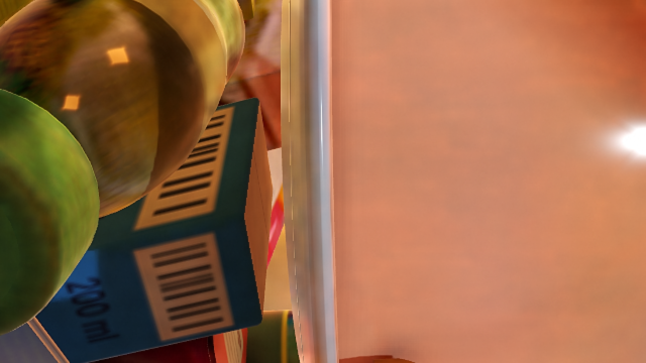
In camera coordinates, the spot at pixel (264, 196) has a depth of 186 mm.
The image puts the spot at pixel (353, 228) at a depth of 87 mm.
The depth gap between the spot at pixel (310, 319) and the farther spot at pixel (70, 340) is 70 mm.
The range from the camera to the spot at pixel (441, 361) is 93 mm.
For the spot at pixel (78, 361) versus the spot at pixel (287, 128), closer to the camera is the spot at pixel (287, 128).
